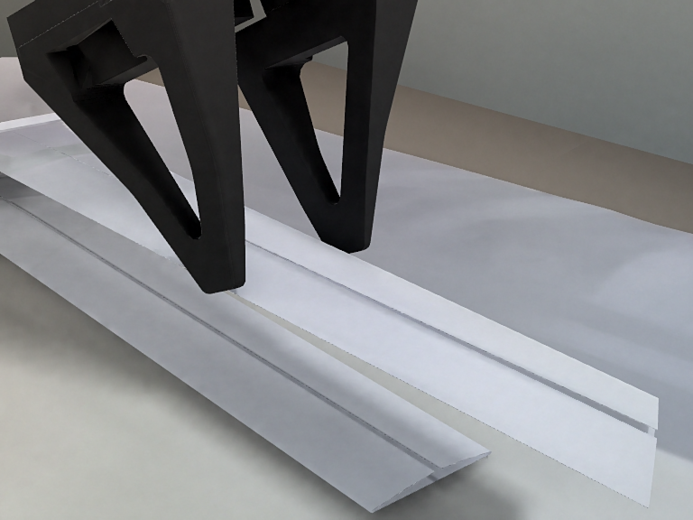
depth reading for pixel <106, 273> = 37.0 centimetres
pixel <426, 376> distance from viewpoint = 25.0 centimetres
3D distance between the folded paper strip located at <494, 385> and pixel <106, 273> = 17.0 centimetres
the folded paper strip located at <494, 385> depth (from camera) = 24.7 centimetres
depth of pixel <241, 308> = 36.3 centimetres
